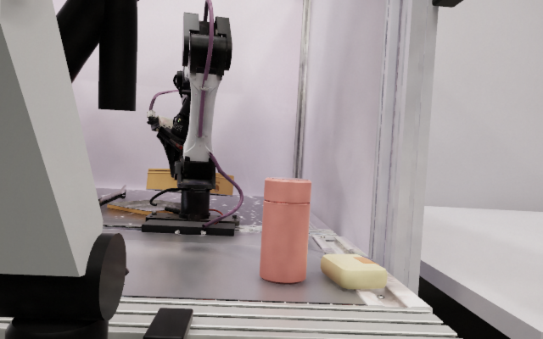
Question: What depth would a depth sensor at the camera report for the pale yellow box seen at x=350, y=268 (cm)?
Answer: 52.4cm

Question: What depth would a depth sensor at the camera report for the point at x=442, y=219 (cm)?
Answer: 140.0cm

Question: What depth would a depth sensor at the camera report for the point at x=433, y=171 (cm)?
Answer: 180.6cm

Question: What depth would a depth sensor at the camera report for the pink flask seen at x=291, y=243 (cm)?
Answer: 52.9cm

Question: What depth would a depth sensor at the camera report for the point at x=95, y=220 (cm)?
Answer: 23.5cm

Question: What depth would a depth sensor at the camera report for the point at x=421, y=163 (cm)?
Answer: 62.9cm

Question: Find the depth of the point at x=331, y=291. (in cm)
Answer: 51.4cm

Question: Estimate the camera's range to the point at x=523, y=253. (in cm)
Answer: 90.2cm

